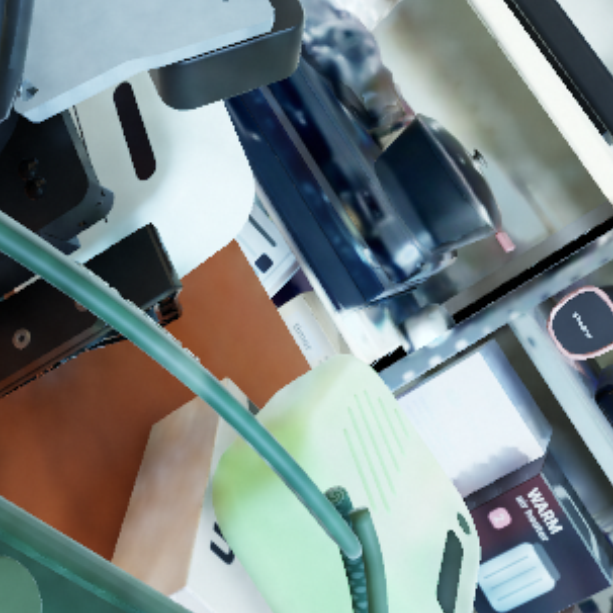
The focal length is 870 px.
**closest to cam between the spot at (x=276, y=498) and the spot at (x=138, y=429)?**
The spot at (x=276, y=498)

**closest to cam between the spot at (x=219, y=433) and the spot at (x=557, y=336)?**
The spot at (x=219, y=433)

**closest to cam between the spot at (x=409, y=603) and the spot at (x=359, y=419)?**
The spot at (x=409, y=603)

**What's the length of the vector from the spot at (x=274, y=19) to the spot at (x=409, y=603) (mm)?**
160 millimetres

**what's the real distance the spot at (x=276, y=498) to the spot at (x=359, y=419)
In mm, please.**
47 millimetres

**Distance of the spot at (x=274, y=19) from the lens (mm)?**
220 millimetres

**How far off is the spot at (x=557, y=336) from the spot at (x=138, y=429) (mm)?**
1173 millimetres

